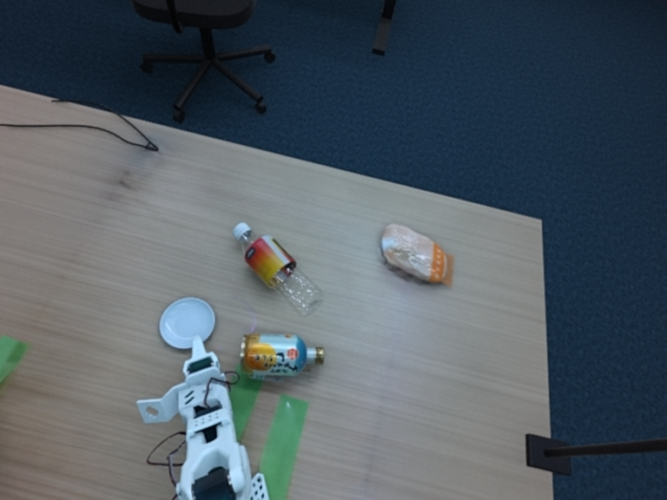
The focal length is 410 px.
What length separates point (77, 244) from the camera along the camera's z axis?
2.486 feet

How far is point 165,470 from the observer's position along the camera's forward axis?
0.60 metres

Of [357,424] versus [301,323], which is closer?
[357,424]

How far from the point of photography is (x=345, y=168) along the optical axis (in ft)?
5.98

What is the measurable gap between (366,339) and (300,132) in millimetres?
1377

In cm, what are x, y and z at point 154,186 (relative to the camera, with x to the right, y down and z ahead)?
(-36.7, -13.1, 83.7)

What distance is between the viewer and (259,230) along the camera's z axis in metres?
0.82

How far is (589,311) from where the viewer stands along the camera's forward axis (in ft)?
5.30

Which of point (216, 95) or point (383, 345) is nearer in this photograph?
point (383, 345)

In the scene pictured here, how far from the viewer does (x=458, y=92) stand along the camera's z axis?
215.8cm

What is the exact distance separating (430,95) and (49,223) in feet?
6.11

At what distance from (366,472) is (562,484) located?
1.03m

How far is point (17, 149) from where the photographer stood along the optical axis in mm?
842

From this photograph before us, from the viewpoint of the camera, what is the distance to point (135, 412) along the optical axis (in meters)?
0.64

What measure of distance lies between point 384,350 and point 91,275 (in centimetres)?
54.0

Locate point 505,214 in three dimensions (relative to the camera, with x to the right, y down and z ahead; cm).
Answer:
(38.0, -7.8, 90.5)

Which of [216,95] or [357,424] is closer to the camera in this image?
[357,424]
